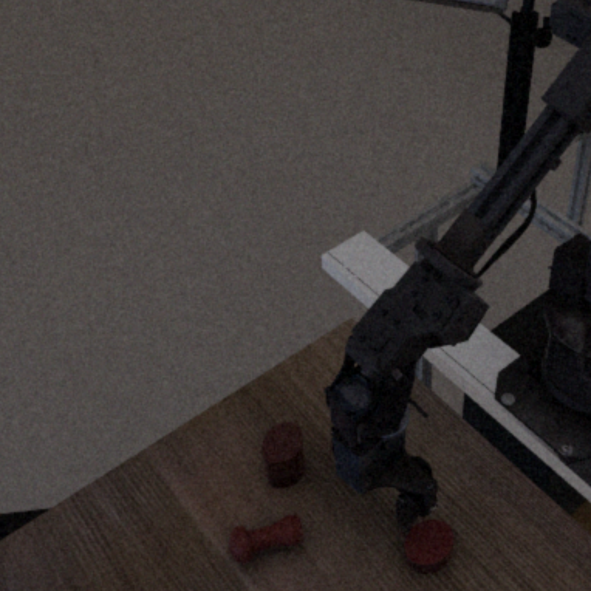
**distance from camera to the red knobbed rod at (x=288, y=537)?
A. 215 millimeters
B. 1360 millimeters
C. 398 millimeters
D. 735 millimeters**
D. 735 millimeters

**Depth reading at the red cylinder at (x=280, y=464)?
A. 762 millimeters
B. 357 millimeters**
A. 762 millimeters

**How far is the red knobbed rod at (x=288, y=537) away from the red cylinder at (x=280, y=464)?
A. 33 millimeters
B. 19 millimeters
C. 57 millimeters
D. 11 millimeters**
C. 57 millimeters

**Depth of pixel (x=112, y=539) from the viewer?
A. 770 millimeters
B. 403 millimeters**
A. 770 millimeters

